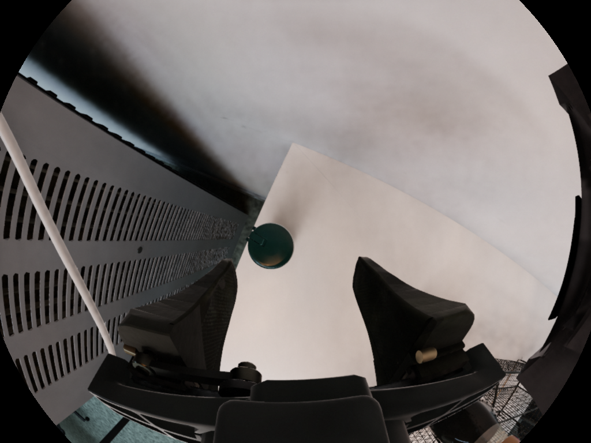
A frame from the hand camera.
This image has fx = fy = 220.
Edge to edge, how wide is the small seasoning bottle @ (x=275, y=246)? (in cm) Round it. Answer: 4 cm
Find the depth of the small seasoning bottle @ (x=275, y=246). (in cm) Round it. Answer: 16 cm
